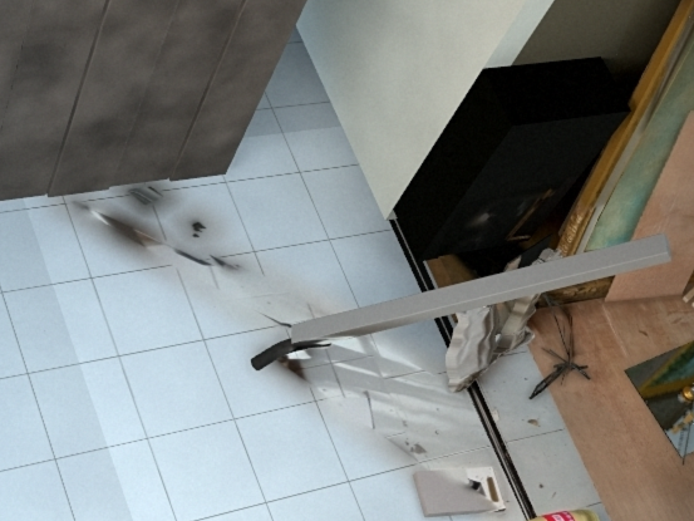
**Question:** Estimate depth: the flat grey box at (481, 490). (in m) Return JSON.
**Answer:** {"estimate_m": 4.38}

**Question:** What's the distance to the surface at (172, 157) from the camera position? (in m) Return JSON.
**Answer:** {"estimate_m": 4.55}

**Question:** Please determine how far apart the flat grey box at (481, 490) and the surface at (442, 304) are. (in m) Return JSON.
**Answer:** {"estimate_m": 0.59}

